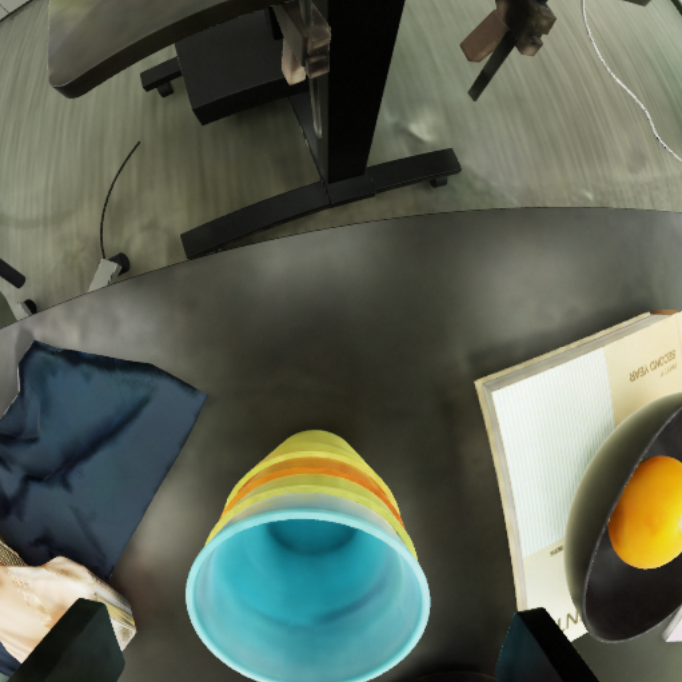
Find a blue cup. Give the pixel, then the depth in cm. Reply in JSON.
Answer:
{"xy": [322, 554], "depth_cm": 17.0}

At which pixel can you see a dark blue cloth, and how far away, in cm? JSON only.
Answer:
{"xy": [71, 403], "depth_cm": 21.9}

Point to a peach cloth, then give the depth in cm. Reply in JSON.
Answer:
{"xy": [15, 603], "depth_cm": 14.9}

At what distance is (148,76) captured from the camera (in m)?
0.831

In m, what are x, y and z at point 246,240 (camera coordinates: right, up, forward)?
(-0.245, 0.266, 0.946)

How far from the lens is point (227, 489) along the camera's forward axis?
22.7 cm

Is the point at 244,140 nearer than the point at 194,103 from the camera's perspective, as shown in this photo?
No

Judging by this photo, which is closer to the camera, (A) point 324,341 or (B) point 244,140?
(A) point 324,341

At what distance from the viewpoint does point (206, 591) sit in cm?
10.1

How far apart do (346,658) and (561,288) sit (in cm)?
25.7

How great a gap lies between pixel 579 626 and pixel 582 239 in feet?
1.020

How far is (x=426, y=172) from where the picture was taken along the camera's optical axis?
878 mm

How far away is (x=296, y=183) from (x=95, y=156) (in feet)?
2.197

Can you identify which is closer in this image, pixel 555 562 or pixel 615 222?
pixel 555 562

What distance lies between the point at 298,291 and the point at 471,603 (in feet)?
0.895

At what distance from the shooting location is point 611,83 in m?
1.004

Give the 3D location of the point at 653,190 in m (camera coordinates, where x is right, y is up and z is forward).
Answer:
(1.181, 0.611, 1.012)

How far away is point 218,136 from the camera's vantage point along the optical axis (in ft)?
3.080

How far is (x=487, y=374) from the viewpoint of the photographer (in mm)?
235

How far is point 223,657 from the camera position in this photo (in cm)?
9.0
